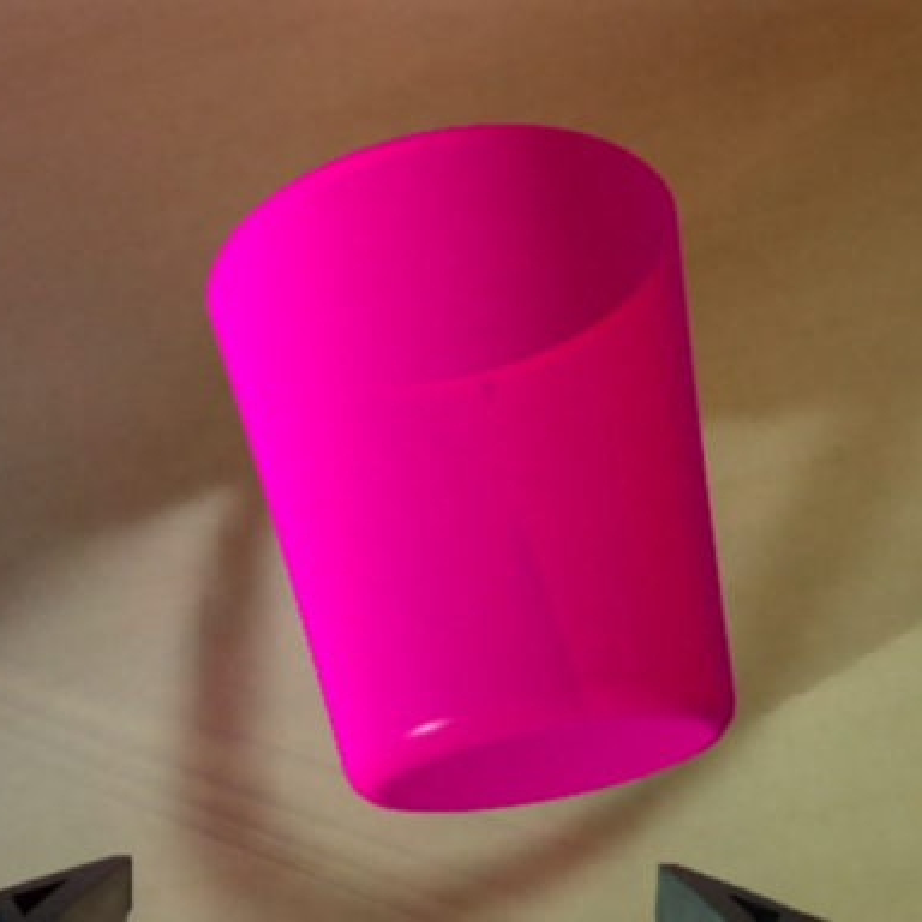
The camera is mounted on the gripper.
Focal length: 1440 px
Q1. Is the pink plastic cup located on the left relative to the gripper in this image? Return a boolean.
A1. False

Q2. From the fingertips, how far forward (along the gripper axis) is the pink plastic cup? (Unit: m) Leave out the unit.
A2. 0.07

